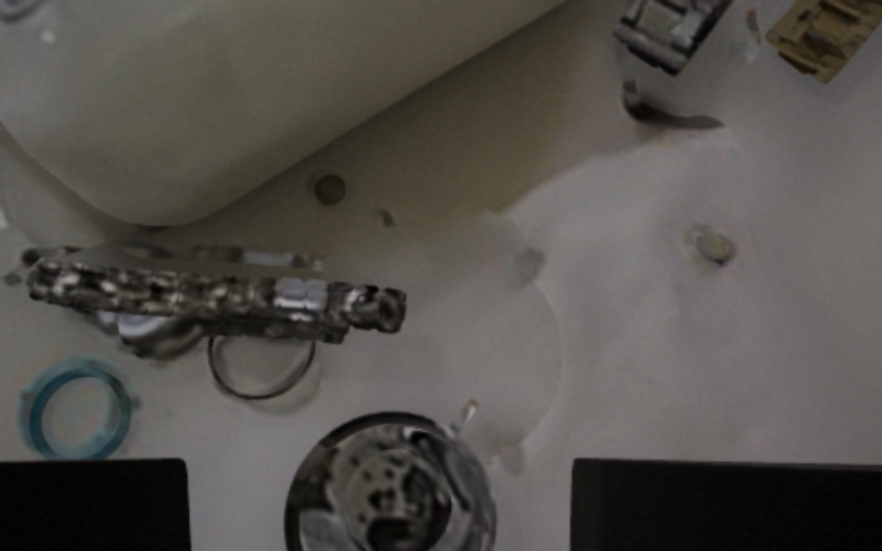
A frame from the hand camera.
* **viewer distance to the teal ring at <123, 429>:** 133 mm
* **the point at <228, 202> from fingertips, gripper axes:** 32 mm to the left, 36 mm up, 51 mm forward
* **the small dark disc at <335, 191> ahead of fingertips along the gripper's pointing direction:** 62 mm
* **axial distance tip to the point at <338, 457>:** 39 mm
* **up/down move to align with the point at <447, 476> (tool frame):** 12 mm down
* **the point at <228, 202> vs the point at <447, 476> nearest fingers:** the point at <447, 476>
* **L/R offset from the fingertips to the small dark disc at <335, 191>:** 14 mm to the left
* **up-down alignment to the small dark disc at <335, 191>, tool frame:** 38 mm up
